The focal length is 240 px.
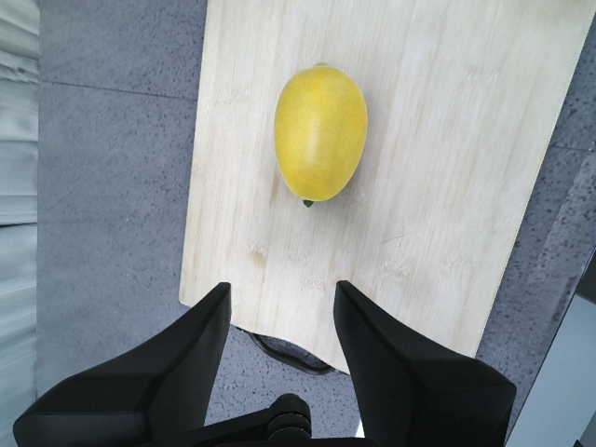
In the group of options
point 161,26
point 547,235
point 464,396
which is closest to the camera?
point 464,396

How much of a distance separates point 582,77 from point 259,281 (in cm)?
27.5

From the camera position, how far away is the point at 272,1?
0.195m

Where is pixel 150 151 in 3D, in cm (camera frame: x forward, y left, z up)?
(28.1, 17.4, 8.5)

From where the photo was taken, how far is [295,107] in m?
0.132

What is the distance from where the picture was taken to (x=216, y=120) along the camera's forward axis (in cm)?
22.5

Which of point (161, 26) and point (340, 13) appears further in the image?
point (161, 26)

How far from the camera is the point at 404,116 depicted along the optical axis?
172 mm

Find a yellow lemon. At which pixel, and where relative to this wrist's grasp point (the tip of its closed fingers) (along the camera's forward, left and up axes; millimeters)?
[323, 115], offset (9, -21, 96)

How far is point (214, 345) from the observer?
8.8 centimetres

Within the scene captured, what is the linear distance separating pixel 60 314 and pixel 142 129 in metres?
0.333

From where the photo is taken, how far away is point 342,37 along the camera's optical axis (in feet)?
0.591

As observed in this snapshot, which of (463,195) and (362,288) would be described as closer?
(463,195)

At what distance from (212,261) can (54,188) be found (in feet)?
0.999

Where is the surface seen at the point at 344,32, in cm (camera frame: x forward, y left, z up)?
(17.9, -3.5, 14.4)

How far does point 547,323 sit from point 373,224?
0.141 meters

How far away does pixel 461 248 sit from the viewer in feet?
0.552

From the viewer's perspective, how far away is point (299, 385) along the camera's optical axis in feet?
0.808
